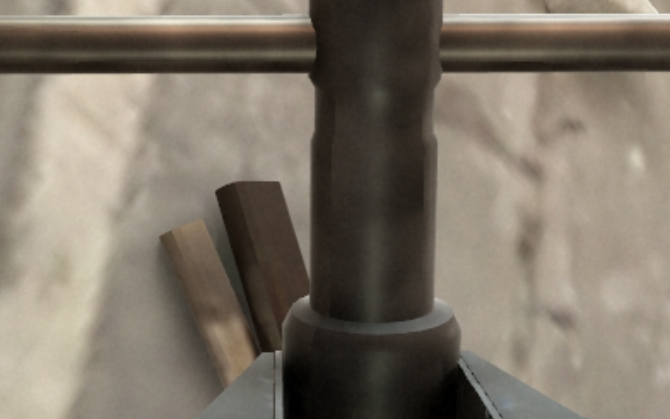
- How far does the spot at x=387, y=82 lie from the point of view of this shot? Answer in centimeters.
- roughly 11.6 centimeters
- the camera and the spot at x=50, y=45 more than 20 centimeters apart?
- no
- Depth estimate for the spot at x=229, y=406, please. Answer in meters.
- roughly 0.108 meters
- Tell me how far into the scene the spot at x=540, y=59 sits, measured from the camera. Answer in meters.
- roughly 0.120 meters
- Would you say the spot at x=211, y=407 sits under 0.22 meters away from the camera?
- yes
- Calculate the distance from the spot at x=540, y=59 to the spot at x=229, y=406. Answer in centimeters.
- roughly 4.2 centimeters
